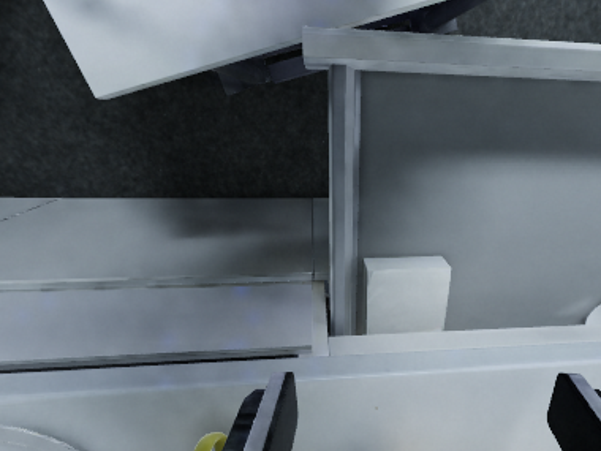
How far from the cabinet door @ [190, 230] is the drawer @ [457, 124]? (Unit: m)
~0.544 m
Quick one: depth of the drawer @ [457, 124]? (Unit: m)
~0.465 m
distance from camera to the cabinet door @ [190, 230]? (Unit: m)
~0.819 m
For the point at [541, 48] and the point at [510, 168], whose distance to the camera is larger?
The point at [510, 168]
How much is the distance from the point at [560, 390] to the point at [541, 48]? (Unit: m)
~0.316 m
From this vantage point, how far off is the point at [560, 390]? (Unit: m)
~0.104 m
